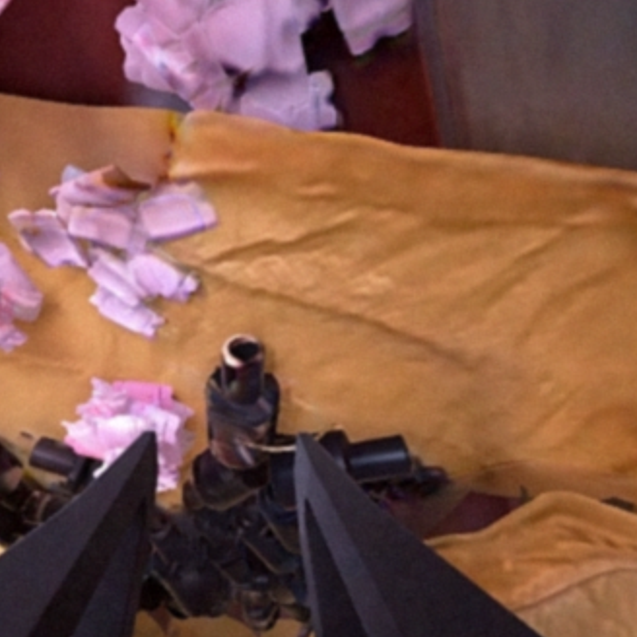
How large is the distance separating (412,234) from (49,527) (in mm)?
90

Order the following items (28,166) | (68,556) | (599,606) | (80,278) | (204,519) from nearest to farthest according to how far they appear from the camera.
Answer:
1. (68,556)
2. (28,166)
3. (80,278)
4. (599,606)
5. (204,519)

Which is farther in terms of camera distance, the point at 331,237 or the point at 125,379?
the point at 125,379

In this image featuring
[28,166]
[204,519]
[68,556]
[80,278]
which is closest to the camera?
[68,556]

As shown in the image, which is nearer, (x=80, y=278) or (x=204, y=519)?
(x=80, y=278)

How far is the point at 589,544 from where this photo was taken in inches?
5.06

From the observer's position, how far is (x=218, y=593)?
22.4cm

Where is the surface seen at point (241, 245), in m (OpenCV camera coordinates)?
(-0.023, -0.021, 0.108)

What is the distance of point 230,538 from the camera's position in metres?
0.227

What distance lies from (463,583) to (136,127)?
0.103m

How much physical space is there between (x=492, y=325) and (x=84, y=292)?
12.4cm

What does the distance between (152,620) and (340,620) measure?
0.451m

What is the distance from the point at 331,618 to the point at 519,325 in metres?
0.078

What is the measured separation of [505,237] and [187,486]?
173 millimetres

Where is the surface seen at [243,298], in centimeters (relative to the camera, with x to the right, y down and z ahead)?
(-2.6, -0.8, 12.7)

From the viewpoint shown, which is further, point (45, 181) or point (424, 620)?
point (45, 181)

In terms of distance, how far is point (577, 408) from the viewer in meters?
0.133

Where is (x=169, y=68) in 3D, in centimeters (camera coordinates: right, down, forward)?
(-3.1, -5.2, 7.5)

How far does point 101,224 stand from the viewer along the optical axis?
97 mm

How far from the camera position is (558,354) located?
118mm

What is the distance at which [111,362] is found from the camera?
153 mm

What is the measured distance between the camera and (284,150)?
80 mm

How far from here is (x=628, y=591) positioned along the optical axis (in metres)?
0.141
